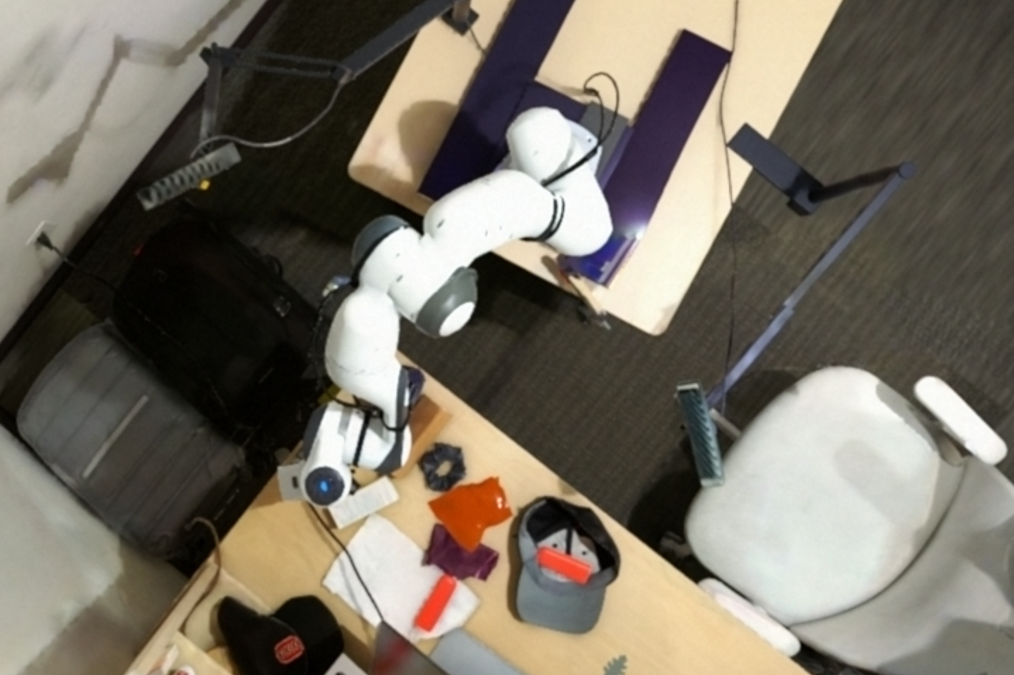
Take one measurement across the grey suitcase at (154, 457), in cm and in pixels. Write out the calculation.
True size: about 55.7 cm
Opposite edges: (49, 363), (218, 514)
Apparent size = sqrt((218 - 49)^2 + (514 - 363)^2) = 227 px
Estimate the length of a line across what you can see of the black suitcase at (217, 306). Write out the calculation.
True size: about 50.4 cm
Opposite edges: (144, 244), (300, 376)
Apparent size = sqrt((300 - 144)^2 + (376 - 244)^2) = 204 px
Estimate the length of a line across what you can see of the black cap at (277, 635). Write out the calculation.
True size: about 21.5 cm
Opposite edges: (229, 655), (332, 613)
Apparent size = sqrt((332 - 229)^2 + (655 - 613)^2) = 111 px
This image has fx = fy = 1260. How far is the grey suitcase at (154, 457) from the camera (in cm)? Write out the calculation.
Depth = focal length * true size / apparent size = 1260 * 55.7 / 227 = 309.2 cm
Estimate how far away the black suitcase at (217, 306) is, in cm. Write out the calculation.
Depth = focal length * true size / apparent size = 1260 * 50.4 / 204 = 311.3 cm
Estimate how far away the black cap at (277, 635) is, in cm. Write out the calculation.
Depth = focal length * true size / apparent size = 1260 * 21.5 / 111 = 244.1 cm
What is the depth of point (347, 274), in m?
3.285
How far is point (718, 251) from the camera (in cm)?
322.2
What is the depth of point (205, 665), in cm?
203.2
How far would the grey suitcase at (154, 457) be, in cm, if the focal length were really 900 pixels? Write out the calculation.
Depth = focal length * true size / apparent size = 900 * 55.7 / 227 = 220.8 cm
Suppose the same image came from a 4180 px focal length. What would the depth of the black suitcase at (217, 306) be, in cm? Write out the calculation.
Depth = focal length * true size / apparent size = 4180 * 50.4 / 204 = 1032.7 cm
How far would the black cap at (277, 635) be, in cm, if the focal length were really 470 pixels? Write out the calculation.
Depth = focal length * true size / apparent size = 470 * 21.5 / 111 = 91.0 cm
